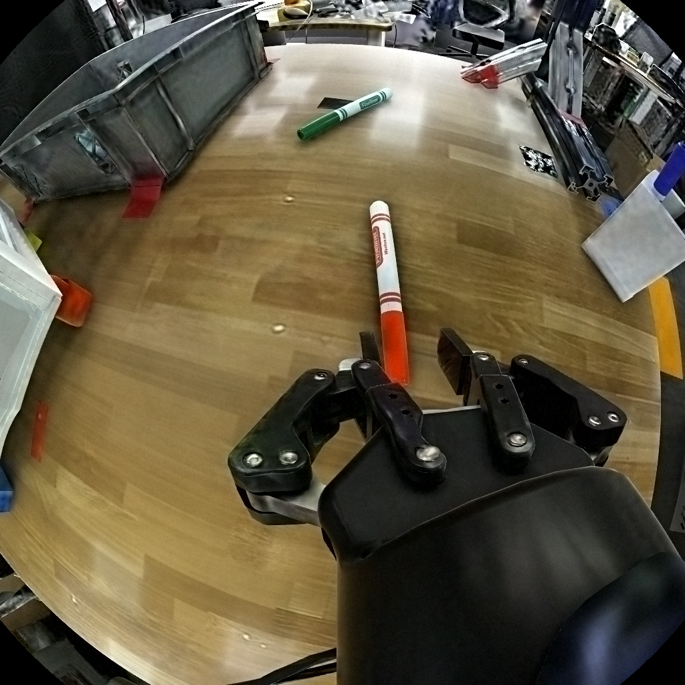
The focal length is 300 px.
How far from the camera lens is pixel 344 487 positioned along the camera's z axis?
0.071 meters

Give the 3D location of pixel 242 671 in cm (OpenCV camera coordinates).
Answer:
(-7.5, 24.8, 12.1)

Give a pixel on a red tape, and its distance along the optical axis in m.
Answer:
[144, 207], 0.241 m

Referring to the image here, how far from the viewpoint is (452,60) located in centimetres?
33.1

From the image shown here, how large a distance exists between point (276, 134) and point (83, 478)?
372 millimetres

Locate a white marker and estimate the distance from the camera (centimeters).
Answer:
[360,103], 25.7 centimeters

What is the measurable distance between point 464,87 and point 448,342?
40.4 centimetres

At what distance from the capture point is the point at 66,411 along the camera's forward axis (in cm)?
18.4

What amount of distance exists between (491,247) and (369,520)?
0.221 meters

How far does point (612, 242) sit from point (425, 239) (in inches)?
6.77

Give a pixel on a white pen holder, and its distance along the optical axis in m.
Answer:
(659, 248), 0.133 m

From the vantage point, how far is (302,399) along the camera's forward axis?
0.337 feet

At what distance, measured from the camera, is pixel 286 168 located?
0.798 ft

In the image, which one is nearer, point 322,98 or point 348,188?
point 348,188

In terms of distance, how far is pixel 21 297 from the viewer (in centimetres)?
11.8

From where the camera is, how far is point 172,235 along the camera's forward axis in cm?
22.7

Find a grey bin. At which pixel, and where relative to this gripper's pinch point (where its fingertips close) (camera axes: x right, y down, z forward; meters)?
[218,60], offset (-0.179, -0.329, 0.054)

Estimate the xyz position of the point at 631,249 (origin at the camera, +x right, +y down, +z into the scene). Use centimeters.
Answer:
(23.8, -7.7, 16.1)

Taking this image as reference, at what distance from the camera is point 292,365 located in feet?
0.624

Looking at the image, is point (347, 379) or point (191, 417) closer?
point (347, 379)

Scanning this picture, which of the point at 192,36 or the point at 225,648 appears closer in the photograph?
the point at 225,648
